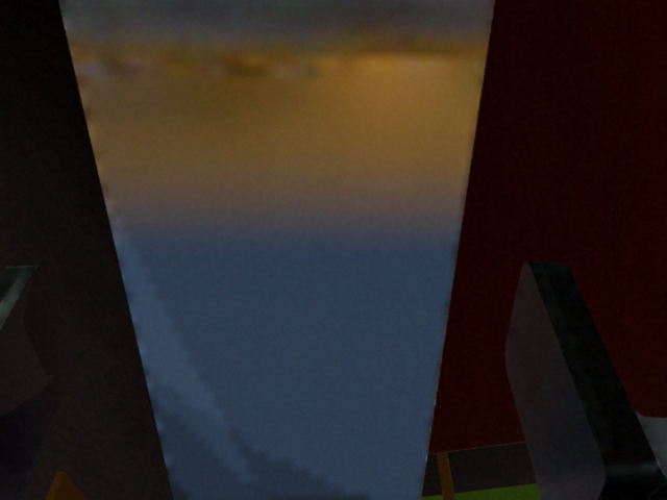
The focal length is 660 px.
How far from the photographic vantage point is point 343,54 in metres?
0.072

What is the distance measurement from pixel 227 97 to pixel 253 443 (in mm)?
62

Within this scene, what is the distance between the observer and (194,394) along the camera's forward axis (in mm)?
104

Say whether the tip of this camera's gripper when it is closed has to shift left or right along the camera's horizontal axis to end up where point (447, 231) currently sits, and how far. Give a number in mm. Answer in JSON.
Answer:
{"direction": "right", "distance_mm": 22}

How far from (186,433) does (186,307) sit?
0.092 ft

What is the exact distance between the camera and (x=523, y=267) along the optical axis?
0.097 meters

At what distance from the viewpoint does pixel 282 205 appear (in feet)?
0.273

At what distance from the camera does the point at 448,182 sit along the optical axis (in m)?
0.081

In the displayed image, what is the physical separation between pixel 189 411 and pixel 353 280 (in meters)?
0.038

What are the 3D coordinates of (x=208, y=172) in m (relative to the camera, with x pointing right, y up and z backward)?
(-0.015, 0.009, -0.080)

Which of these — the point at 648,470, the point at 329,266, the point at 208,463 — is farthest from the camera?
the point at 208,463

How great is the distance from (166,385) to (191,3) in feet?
0.194

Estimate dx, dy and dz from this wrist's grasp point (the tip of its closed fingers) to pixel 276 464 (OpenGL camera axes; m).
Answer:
(-0.003, -0.032, -0.006)

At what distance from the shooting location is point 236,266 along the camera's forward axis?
89 millimetres

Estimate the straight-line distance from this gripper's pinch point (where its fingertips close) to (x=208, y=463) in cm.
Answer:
3.6

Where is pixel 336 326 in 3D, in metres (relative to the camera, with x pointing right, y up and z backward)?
(0.000, -0.011, -0.095)

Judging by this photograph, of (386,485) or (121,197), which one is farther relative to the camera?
(386,485)

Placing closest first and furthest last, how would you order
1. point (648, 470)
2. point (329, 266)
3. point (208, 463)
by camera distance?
1. point (648, 470)
2. point (329, 266)
3. point (208, 463)

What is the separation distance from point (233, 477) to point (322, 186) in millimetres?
62

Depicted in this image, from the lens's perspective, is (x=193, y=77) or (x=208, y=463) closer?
(x=193, y=77)

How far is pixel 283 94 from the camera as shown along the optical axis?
0.075 metres

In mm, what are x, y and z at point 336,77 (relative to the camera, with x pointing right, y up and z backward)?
(0, 19, -73)

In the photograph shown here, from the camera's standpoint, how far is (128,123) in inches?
3.02

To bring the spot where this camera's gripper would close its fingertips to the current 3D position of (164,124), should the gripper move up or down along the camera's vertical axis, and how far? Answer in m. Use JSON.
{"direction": "up", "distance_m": 0.020}

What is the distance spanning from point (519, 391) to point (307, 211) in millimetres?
43

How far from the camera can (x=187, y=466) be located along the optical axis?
0.377 feet
